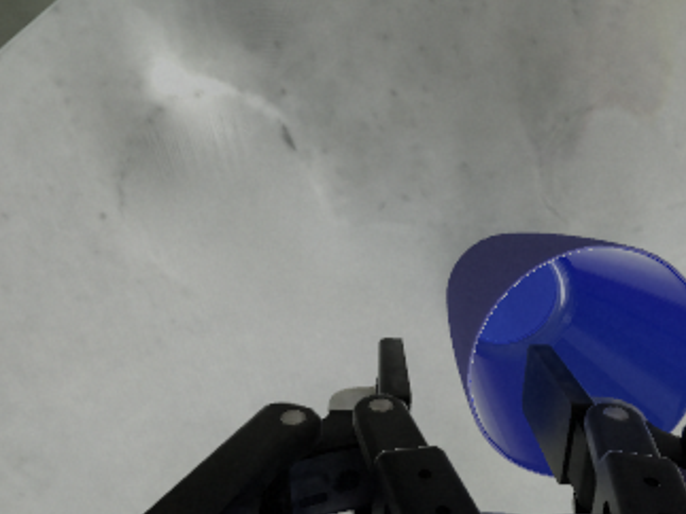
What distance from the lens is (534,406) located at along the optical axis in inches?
6.24

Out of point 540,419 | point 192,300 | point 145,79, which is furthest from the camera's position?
point 192,300

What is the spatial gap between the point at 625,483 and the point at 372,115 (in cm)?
16.7

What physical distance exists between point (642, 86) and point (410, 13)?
10.0cm

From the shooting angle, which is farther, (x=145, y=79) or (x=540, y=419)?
(x=145, y=79)

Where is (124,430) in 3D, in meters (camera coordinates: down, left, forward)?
(0.074, 0.092, 0.252)

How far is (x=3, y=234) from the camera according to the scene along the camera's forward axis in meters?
0.228

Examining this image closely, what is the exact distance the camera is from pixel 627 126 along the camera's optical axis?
0.772 feet

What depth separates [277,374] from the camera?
25.1 cm

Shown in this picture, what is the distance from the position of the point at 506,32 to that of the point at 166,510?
20.4cm

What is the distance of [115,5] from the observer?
21.1 centimetres

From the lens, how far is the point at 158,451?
0.256 meters

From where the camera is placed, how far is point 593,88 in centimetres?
23.1

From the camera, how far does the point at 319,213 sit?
235mm

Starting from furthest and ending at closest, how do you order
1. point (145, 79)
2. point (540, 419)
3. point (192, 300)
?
point (192, 300) → point (145, 79) → point (540, 419)

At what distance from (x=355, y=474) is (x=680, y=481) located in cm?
6.0

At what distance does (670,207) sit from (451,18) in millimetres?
125

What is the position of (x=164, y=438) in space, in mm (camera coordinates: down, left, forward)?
(78, 76, 254)

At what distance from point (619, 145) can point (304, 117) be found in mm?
131

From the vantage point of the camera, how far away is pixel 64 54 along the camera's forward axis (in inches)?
8.42

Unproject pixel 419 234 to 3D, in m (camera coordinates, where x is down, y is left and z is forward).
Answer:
(-0.009, -0.032, 0.240)

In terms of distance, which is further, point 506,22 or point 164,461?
point 164,461
